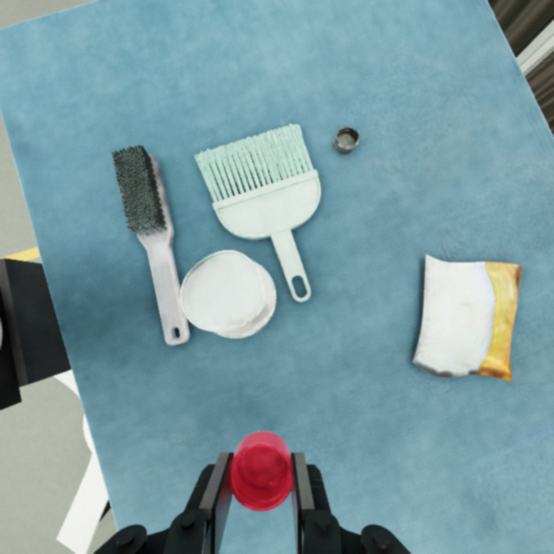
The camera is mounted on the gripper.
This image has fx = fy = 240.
1. Is the dark grey cap at <344, 138> farther from the camera than the red cap at <258, 471>, or is it the other way around? Answer in a sentence.
Checking the dark grey cap at <344, 138> against the red cap at <258, 471>, the farther from the camera turns out to be the dark grey cap.
2. Is pixel <428, 550> farther from the camera than pixel <234, 301>, or is it the other way around? Answer in a sentence.
Checking pixel <428, 550> against pixel <234, 301>, the farther from the camera turns out to be pixel <428, 550>.
3. Is pixel <160, 51> farther from the camera than pixel <238, 494>, or is it the other way around? Answer in a sentence.
Checking pixel <160, 51> against pixel <238, 494>, the farther from the camera turns out to be pixel <160, 51>.
4. Is pixel <552, 470> farther from the camera than pixel <45, 61>, or is it the other way around? Answer in a sentence.
Checking pixel <552, 470> against pixel <45, 61>, the farther from the camera turns out to be pixel <45, 61>.
5. What's the camera's distance to the grey brush at <154, 233>? Answer in a sentence.
The z-distance from the camera to the grey brush at <154, 233> is 255 millimetres.
6. Tell me how far into the scene pixel <122, 503> sits, measured from the camera. Answer in a sentence.
Measured from the camera, pixel <122, 503> is 241 millimetres away.
7. Distance from the grey brush at <154, 233> to the red cap at <258, 471>? Answer in a sentence.
A straight line from the red cap at <258, 471> to the grey brush at <154, 233> would be 230 millimetres long.
